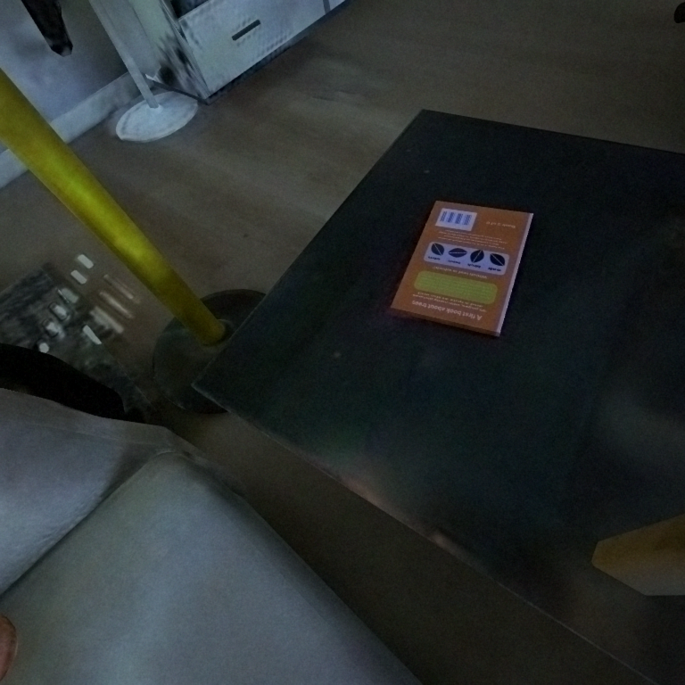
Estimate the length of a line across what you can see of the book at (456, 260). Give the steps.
Real size: about 13.1 cm
Edge pixels: (414, 249), (515, 277)
Size in the image = sqrt((515 - 414)^2 + (277 - 249)^2) = 105 px
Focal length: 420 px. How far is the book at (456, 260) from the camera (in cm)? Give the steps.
Distance = focal length * real size / size in the image = 420 * 13.1 / 105 = 52.4 cm
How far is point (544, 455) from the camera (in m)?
0.400
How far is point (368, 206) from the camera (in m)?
0.624
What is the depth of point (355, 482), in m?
0.418
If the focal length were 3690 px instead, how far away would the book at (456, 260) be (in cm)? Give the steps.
Distance = focal length * real size / size in the image = 3690 * 13.1 / 105 = 460.4 cm
